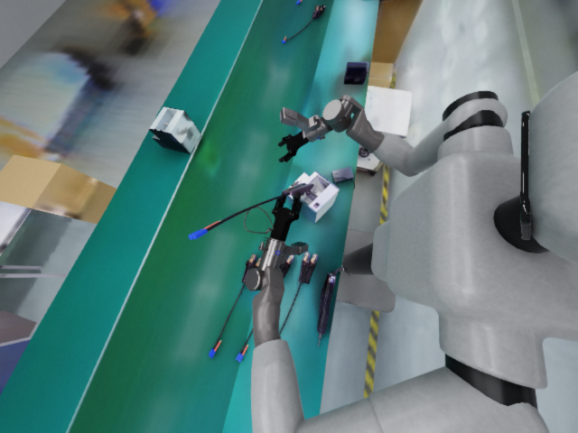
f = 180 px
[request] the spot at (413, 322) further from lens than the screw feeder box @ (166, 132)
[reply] yes
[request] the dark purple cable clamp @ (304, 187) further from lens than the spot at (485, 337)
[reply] yes
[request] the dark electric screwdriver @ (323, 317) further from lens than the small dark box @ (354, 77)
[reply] no
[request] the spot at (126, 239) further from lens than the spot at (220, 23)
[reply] no
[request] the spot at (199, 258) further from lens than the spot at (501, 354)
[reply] yes
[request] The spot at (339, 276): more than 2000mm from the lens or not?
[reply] no
